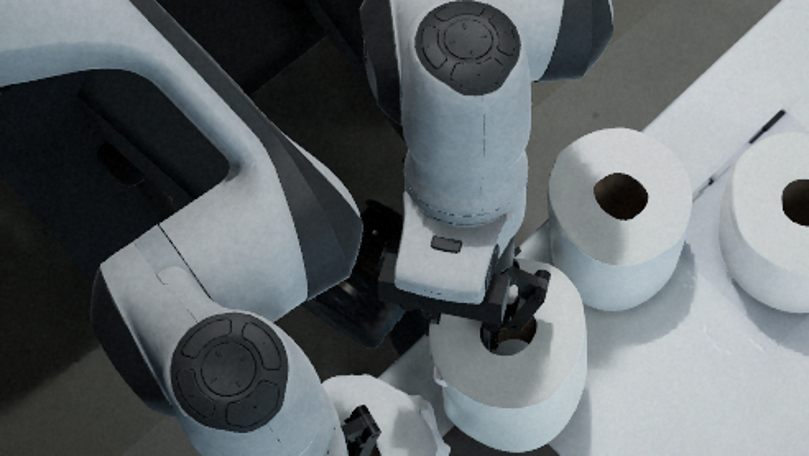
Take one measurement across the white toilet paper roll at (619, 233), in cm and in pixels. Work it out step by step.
Physical size ≈ 16.3 cm
Edge pixels: (619, 128), (619, 310)
Apparent size = 310 - 128 = 182 px
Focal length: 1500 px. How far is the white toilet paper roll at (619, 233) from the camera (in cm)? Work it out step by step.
Depth = focal length · physical size / apparent size = 1500 · 16.3 / 182 = 134.3 cm
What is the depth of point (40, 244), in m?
2.182
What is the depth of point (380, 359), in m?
2.097
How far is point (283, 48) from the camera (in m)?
1.807
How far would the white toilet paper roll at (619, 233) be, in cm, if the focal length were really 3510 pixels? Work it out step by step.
Depth = focal length · physical size / apparent size = 3510 · 16.3 / 182 = 314.4 cm
